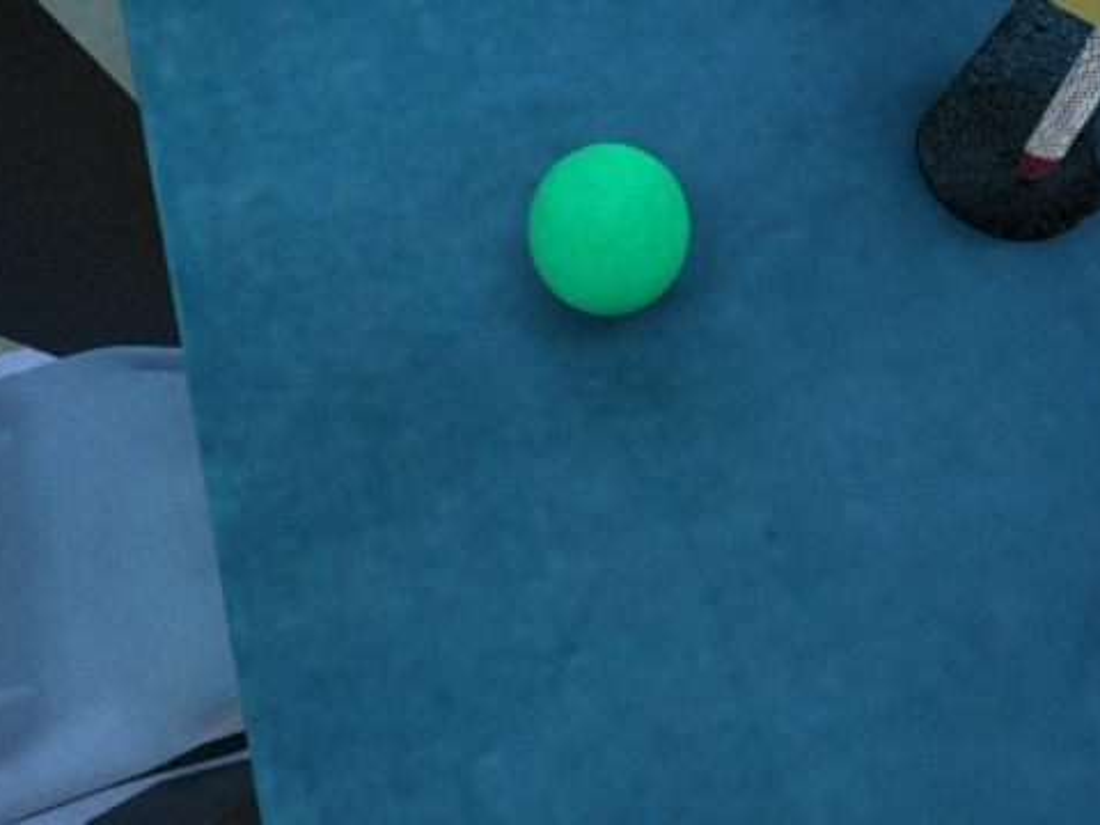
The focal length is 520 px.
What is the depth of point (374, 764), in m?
0.157
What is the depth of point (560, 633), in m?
0.170
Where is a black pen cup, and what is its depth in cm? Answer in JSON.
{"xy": [1059, 202], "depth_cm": 19.5}
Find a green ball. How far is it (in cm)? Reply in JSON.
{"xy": [613, 211], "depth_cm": 15.0}
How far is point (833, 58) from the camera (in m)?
0.238
